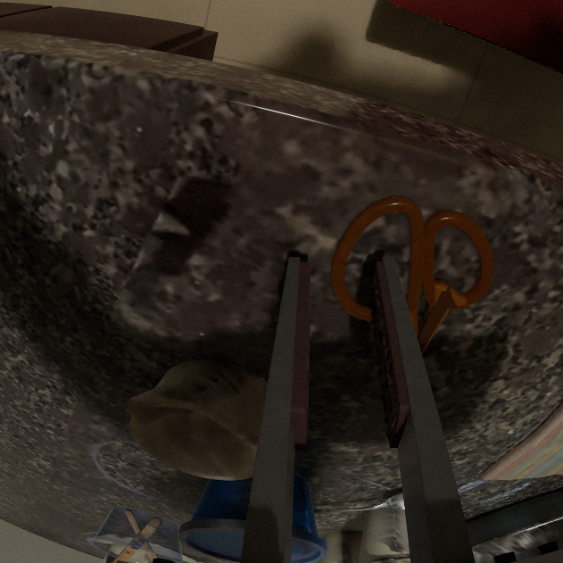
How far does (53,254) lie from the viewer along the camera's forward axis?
6.12 inches

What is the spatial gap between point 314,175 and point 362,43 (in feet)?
2.646

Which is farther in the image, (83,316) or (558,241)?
(83,316)

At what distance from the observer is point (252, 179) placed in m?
0.128

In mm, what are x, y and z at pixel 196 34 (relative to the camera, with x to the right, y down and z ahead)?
(-162, -437, 665)

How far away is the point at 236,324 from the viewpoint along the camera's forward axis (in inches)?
6.61

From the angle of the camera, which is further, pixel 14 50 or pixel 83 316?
pixel 83 316

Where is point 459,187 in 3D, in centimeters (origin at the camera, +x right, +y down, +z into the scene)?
(5.6, -2.9, 12.3)

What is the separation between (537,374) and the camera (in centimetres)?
18.0

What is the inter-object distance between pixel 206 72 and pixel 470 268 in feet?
0.372

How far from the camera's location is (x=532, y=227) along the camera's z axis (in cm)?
13.0

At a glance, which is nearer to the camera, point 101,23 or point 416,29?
point 101,23

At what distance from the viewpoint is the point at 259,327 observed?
0.168m

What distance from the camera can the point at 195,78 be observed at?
0.115 meters

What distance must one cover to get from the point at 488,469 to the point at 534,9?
64.8cm

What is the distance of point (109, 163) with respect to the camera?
0.128 meters

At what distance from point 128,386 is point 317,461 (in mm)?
115

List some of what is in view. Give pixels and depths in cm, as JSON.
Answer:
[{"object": "orange handled scissors", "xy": [450, 297], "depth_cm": 14.4}]
